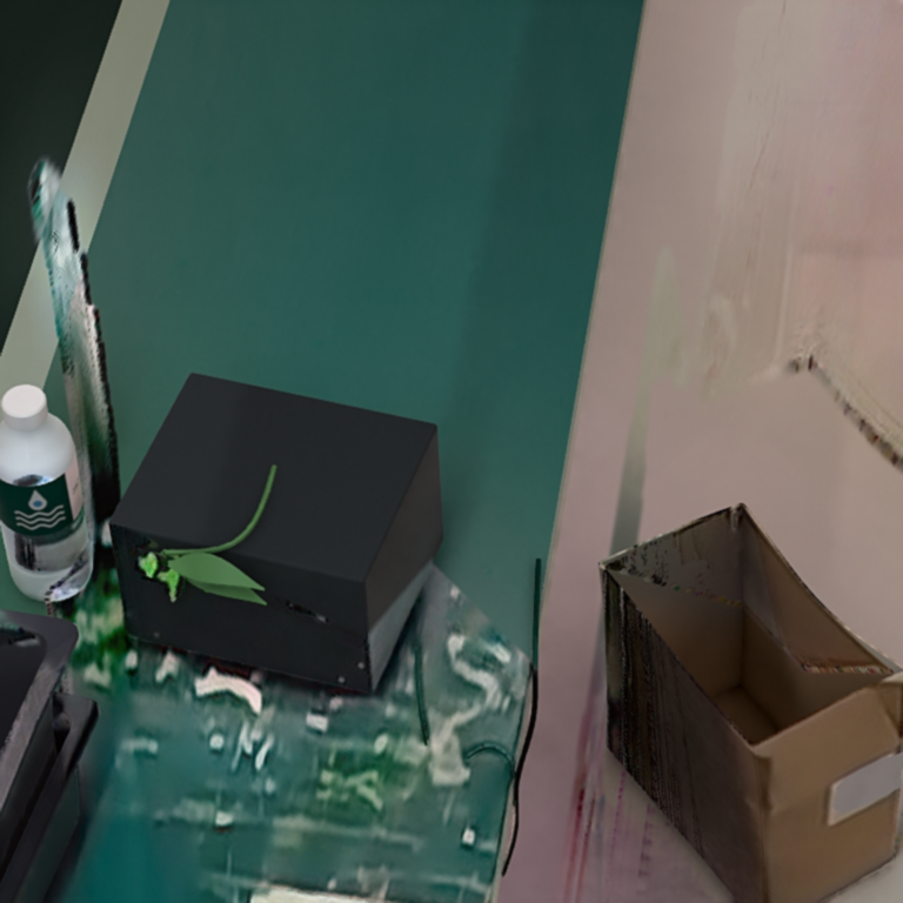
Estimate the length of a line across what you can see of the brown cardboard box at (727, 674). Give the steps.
Real size ≈ 38.6 cm
Edges: (622, 550), (889, 865)
Size in the image = √((889 − 622)² + (865 − 550)²) = 413 px
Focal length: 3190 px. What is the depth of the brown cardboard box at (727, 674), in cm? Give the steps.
Distance from the camera = focal length × real size / size in the image = 3190 × 38.6 / 413 = 298.1 cm
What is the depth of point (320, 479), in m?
2.172
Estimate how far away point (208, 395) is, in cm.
223.0
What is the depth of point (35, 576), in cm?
223.9
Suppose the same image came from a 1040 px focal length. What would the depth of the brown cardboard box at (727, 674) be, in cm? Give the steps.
Distance from the camera = focal length × real size / size in the image = 1040 × 38.6 / 413 = 97.2 cm
